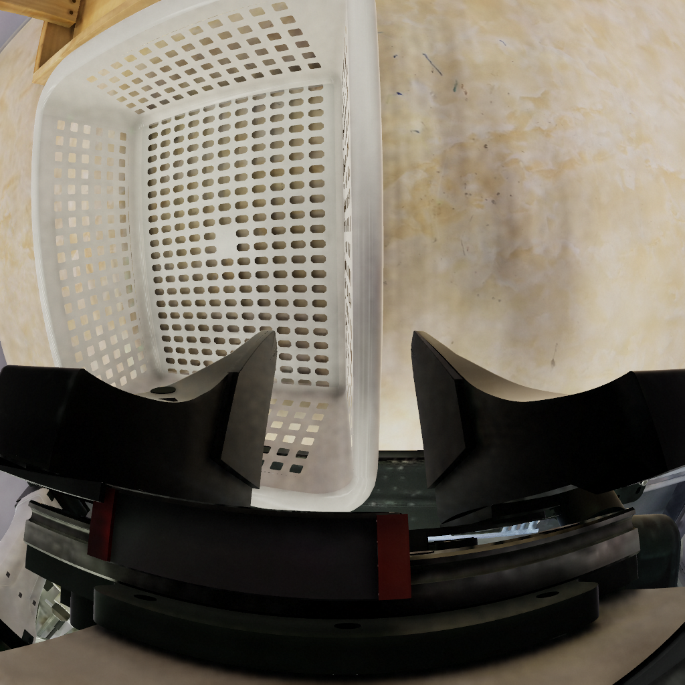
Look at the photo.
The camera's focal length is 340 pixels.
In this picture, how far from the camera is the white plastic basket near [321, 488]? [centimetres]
20.3 cm.
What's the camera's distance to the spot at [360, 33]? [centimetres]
11.2 cm.
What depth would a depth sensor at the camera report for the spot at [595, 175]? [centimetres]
19.5 cm.
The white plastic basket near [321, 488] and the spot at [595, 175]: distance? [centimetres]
31.1 cm.
